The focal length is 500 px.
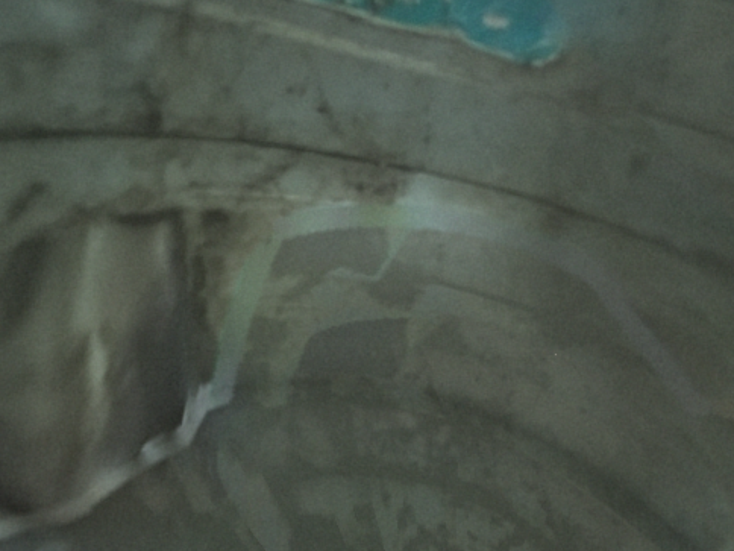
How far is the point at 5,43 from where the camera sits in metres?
0.13

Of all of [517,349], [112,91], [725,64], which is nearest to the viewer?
[112,91]

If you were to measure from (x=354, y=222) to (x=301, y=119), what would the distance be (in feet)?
0.20

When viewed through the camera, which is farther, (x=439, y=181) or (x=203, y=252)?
(x=439, y=181)

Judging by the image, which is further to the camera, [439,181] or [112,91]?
[439,181]

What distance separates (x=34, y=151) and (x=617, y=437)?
0.943 feet

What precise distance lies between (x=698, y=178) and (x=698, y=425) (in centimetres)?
11.7

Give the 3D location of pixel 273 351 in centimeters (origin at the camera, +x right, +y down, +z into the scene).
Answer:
(-4.9, 3.9, 25.5)

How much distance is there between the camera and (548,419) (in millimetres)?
278

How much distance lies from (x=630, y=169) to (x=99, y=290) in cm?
23.5

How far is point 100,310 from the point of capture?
17.6cm

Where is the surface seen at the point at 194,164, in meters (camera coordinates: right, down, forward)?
(-0.070, -0.045, 0.198)

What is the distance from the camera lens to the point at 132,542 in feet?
0.57

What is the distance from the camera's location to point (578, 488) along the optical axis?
0.26 meters

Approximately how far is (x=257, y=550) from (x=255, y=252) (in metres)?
0.12

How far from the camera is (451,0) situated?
20.7 cm

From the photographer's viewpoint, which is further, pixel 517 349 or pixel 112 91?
pixel 517 349

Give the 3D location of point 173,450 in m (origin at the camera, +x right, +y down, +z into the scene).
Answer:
(-0.082, 0.073, 0.207)

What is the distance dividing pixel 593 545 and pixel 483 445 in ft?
0.20

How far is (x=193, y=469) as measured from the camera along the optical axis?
0.668ft

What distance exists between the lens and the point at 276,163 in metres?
0.22

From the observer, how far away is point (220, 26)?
176 millimetres

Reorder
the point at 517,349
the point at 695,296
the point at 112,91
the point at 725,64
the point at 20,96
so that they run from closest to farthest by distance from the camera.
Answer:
1. the point at 20,96
2. the point at 112,91
3. the point at 725,64
4. the point at 695,296
5. the point at 517,349
